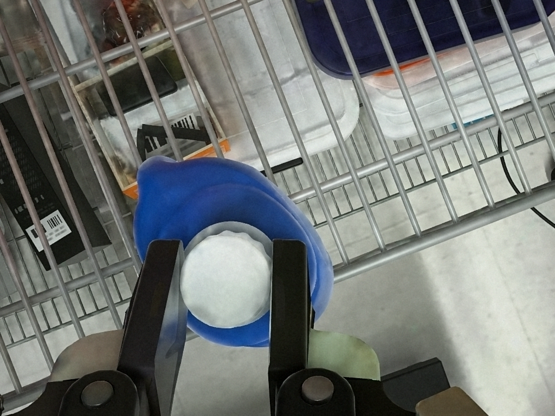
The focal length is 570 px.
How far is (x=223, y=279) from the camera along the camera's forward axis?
4.61 inches

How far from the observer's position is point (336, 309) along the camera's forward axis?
1025 millimetres

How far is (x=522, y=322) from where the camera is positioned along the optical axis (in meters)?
1.024

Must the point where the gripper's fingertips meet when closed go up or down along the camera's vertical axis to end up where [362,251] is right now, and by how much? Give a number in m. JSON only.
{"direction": "down", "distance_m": 0.062}

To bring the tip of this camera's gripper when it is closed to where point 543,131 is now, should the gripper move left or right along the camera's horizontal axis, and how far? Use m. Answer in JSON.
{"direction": "right", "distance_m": 0.147}

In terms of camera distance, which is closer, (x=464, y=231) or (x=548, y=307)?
(x=464, y=231)

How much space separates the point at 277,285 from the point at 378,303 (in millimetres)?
941

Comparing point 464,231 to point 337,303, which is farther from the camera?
point 337,303

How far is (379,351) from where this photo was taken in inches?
40.34

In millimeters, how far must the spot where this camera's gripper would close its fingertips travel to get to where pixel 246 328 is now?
17

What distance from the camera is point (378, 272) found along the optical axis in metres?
1.025

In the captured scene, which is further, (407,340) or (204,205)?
(407,340)

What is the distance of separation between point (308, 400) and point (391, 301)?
0.966 metres

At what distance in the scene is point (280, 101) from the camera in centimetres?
29.3

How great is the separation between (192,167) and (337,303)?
0.896 m

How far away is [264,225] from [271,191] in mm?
21

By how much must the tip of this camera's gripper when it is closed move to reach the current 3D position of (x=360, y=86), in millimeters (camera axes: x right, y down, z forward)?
(53, -77, 158)

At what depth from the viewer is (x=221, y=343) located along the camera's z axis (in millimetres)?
147

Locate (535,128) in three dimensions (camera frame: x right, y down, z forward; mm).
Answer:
(461, -142, 1026)

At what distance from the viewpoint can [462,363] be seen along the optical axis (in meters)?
1.024

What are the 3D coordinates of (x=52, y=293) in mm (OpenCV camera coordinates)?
(-116, 44, 296)

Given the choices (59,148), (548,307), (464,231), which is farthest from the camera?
(548,307)

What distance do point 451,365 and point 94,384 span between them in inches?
40.33

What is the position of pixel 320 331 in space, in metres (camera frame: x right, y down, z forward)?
(0.008, 0.023, 0.108)

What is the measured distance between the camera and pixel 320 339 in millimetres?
106

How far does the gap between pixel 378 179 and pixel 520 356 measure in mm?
404

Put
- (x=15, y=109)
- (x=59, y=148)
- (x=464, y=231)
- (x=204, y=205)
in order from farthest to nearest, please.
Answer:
1. (x=59, y=148)
2. (x=15, y=109)
3. (x=464, y=231)
4. (x=204, y=205)
